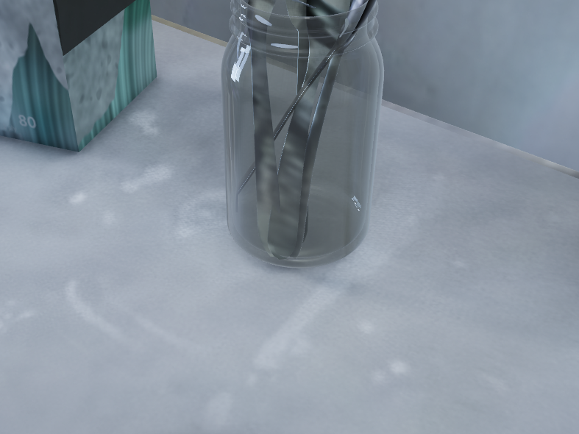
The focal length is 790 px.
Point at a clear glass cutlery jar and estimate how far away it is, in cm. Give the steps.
Location: (319, 123)
Edges: (222, 110), (379, 125)
Span in pixels = √((379 - 222)² + (125 - 110)²) = 158 px
Real span ≈ 7.6 cm
Depth = focal length × real span / span in pixels = 790 × 7.6 / 158 = 38.0 cm
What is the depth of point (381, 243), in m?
0.430
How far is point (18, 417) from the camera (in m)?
0.337
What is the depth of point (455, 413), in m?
0.338
